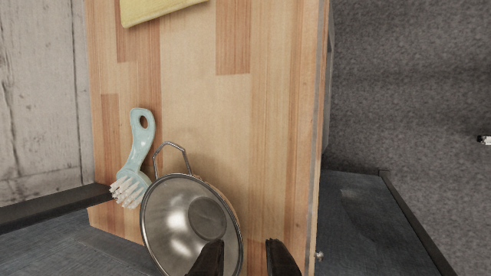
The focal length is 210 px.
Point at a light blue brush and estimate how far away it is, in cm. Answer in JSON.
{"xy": [141, 144], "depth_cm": 21.3}
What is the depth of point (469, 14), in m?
0.540
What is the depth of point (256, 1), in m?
0.155
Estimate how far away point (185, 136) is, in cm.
19.4
